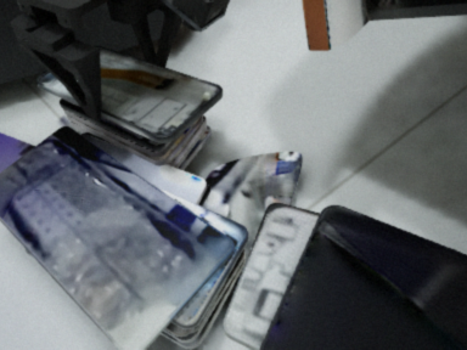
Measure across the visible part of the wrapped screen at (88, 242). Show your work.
Physical span ≈ 8.7 cm
Edges: (53, 278), (149, 182)
Apparent span = √((149 - 53)² + (278 - 182)²) = 136 px
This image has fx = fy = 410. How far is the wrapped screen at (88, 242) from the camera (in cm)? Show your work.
Distance from the camera = focal length × physical span / apparent span = 410 × 8.7 / 136 = 26.2 cm
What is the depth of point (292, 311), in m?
0.17
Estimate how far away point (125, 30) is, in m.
0.45
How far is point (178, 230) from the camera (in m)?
0.26
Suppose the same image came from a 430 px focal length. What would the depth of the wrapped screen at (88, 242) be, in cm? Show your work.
Distance from the camera = focal length × physical span / apparent span = 430 × 8.7 / 136 = 27.5 cm
